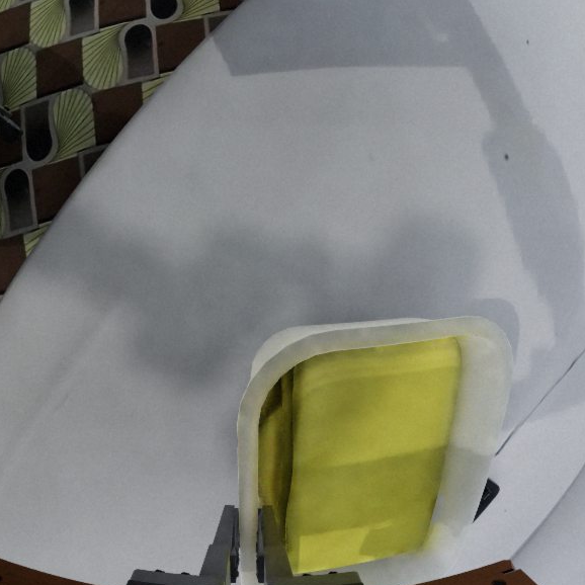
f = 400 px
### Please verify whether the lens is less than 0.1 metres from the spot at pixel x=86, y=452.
no

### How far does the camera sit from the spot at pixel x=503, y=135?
0.262 metres or so.

